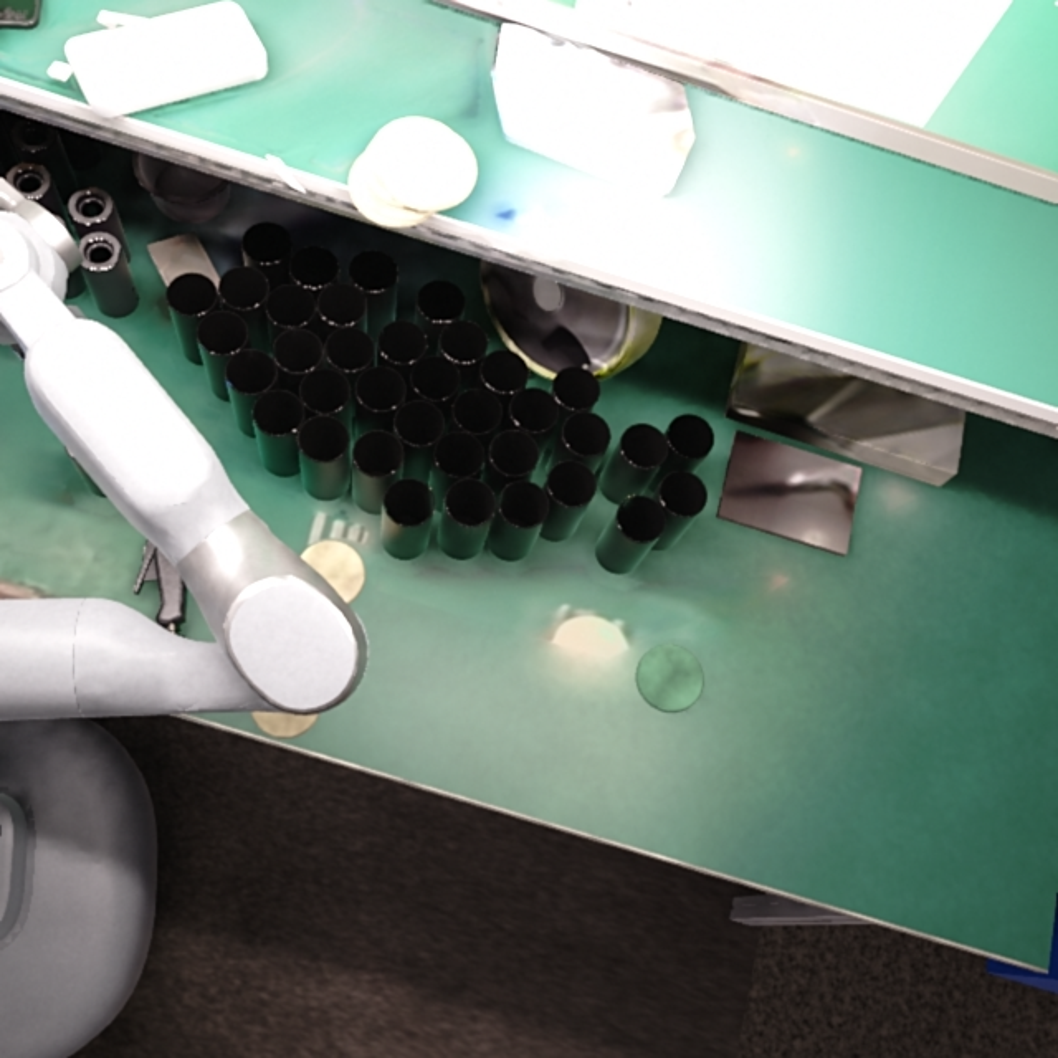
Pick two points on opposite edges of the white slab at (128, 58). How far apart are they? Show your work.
Actual size ~ 16.5 cm
Edges: (56, 77), (251, 27)
Apparent size = sqrt((251 - 56)**2 + (77 - 27)**2) = 201 px
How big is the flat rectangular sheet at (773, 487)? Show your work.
Actual size ~ 16.0 cm
Edges: (725, 473), (854, 513)
Apparent size = sqrt((854 - 725)**2 + (513 - 473)**2) = 135 px
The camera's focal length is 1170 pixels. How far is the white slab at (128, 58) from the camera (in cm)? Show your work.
Depth = focal length * actual size / apparent size = 1170 * 16.5 / 201 = 96.0 cm
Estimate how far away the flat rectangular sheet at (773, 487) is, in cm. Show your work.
Depth = focal length * actual size / apparent size = 1170 * 16.0 / 135 = 138.7 cm
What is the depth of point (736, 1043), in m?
2.053
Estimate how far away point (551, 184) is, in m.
1.018
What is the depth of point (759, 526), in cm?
135.9
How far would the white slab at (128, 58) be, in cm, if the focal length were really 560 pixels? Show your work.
Depth = focal length * actual size / apparent size = 560 * 16.5 / 201 = 46.0 cm
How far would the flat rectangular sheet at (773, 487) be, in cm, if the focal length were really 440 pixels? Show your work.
Depth = focal length * actual size / apparent size = 440 * 16.0 / 135 = 52.1 cm
